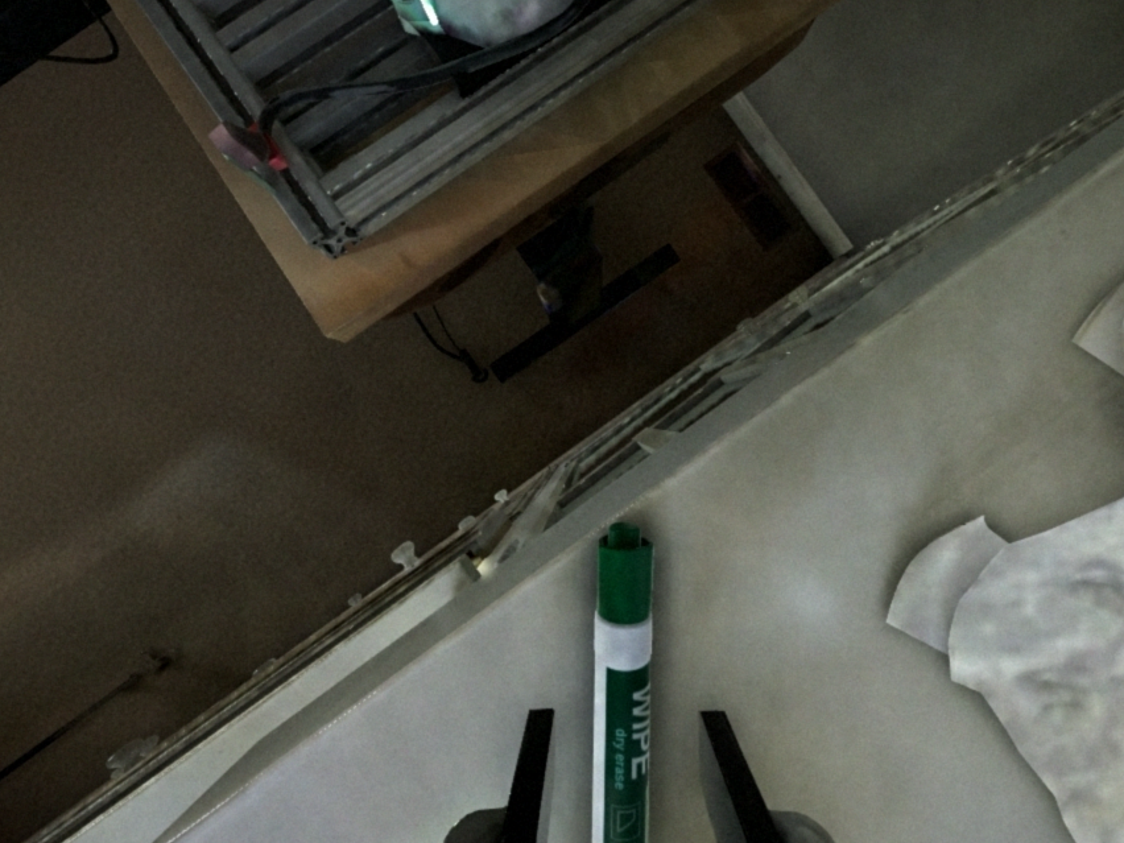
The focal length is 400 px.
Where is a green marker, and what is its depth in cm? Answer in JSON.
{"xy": [612, 837], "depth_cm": 11.7}
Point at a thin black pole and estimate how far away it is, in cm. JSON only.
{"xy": [147, 670], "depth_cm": 113.2}
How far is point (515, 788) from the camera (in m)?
0.088
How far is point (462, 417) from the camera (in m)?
1.208
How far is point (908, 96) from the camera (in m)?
0.820
